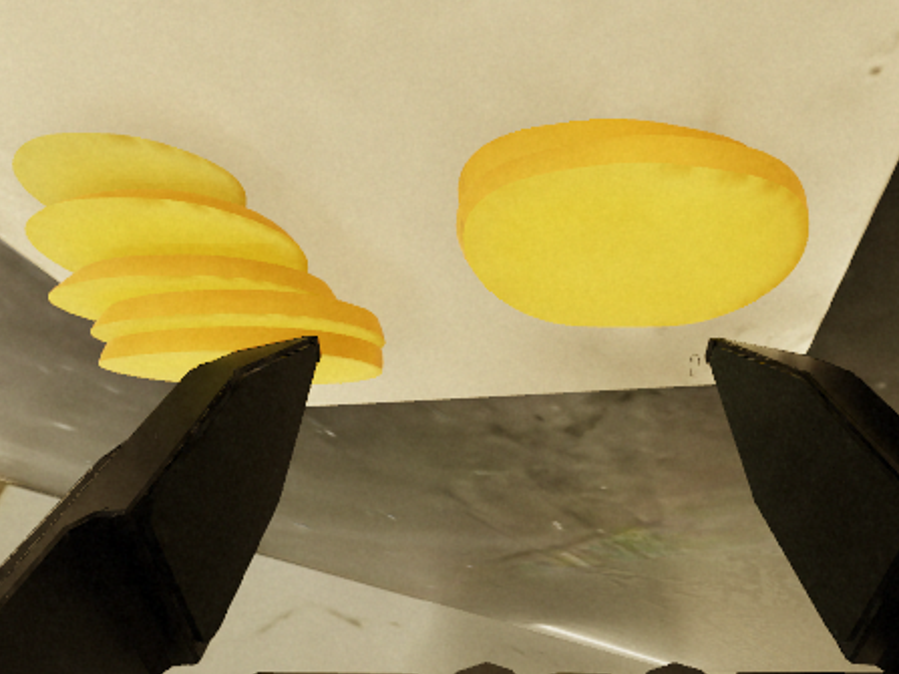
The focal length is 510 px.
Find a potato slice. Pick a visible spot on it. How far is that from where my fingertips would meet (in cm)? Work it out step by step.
Where the fingertips would meet: at (513, 347), depth ≈ 10.6 cm
Potato slice: at (61, 172), depth ≈ 10.1 cm
Forward = object depth − fingertip depth = 10.1 − 10.6 = -0.5 cm
Right of the fingertips ≈ -9.0 cm
Down from the fingertips ≈ -3.5 cm
Total distance = √(forward² + right² + down²) = √((-0.5)² + (-9.0)² + (-3.5)²) = 9.7 cm
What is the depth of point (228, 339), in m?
0.117
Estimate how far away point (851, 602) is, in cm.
6.4
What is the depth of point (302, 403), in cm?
9.6
